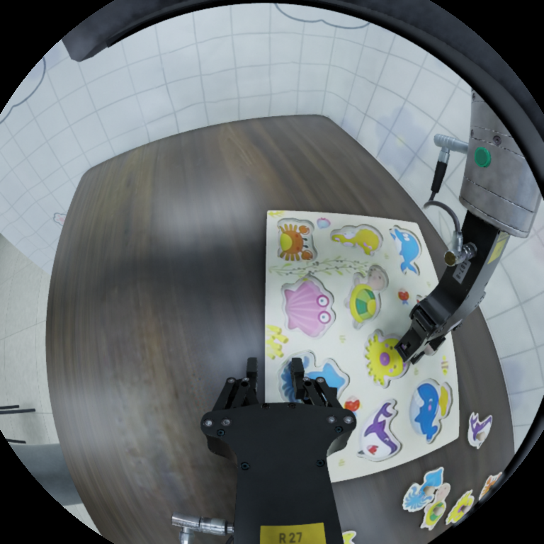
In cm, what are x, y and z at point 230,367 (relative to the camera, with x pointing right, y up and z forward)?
(-3.7, -8.7, 18.1)

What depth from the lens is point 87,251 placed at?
23.0 centimetres

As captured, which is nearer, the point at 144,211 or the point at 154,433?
the point at 154,433

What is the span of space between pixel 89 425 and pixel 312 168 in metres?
0.461

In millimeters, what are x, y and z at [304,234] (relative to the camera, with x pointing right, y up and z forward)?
(38, 43, 248)

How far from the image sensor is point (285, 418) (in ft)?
0.341

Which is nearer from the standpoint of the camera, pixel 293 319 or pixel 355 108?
pixel 293 319

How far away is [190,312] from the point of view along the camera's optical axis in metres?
0.203

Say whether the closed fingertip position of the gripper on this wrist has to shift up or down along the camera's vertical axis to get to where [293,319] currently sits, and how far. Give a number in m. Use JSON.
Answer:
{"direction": "up", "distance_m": 0.033}

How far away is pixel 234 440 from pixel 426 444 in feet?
0.688

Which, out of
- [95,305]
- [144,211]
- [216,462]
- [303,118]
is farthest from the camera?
[303,118]

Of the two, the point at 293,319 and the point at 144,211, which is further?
the point at 144,211

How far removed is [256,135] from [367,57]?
28.1 cm

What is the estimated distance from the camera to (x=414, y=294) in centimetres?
21.4

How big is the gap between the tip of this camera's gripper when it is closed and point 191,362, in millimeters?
78

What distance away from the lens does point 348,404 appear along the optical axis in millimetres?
161

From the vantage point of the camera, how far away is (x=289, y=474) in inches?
2.70

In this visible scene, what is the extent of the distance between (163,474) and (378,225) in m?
0.376

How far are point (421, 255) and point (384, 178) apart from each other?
16.1cm

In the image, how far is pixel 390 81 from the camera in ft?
0.740

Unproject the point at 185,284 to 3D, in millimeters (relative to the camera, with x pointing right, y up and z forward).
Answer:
(-91, -13, 216)

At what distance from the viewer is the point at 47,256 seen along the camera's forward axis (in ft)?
1.439

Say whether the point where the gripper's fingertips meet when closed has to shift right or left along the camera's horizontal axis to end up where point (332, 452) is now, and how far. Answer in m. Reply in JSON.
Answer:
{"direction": "right", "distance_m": 0.035}

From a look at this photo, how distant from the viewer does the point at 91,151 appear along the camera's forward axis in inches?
12.02

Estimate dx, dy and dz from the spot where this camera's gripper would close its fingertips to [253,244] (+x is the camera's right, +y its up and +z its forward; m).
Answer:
(-0.023, 0.110, 0.076)

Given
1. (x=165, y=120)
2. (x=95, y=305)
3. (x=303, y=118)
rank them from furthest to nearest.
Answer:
(x=303, y=118), (x=165, y=120), (x=95, y=305)

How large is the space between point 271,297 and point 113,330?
0.585 ft
